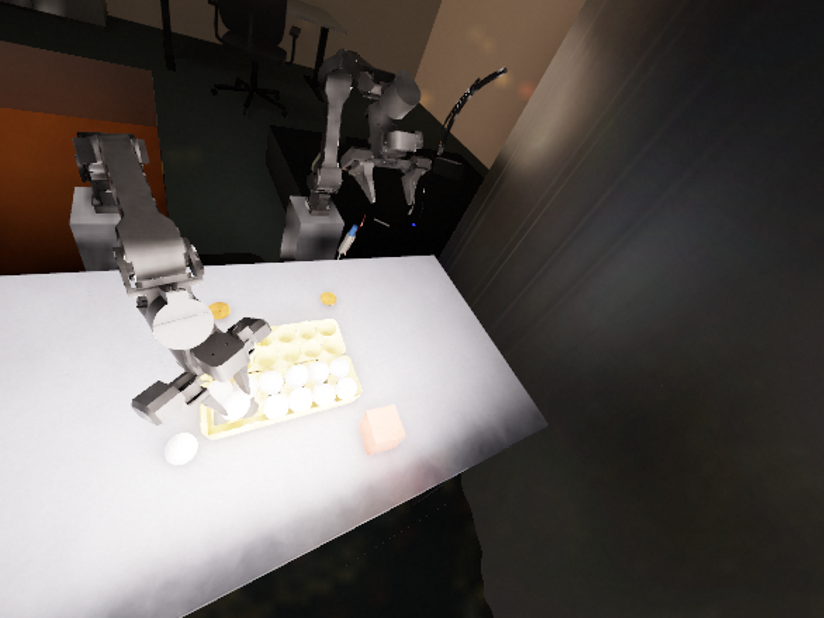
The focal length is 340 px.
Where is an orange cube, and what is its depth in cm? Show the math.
Location: (385, 422)
Edges: (376, 408), (387, 449)
Span in the image = sqrt((387 - 376)^2 + (449 - 408)^2) = 42 px
Real span: about 7.3 cm
Depth = focal length * real span / span in the image = 340 * 7.3 / 42 = 59.1 cm
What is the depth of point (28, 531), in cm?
41.5
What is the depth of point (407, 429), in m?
0.680
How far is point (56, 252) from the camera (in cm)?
106.0
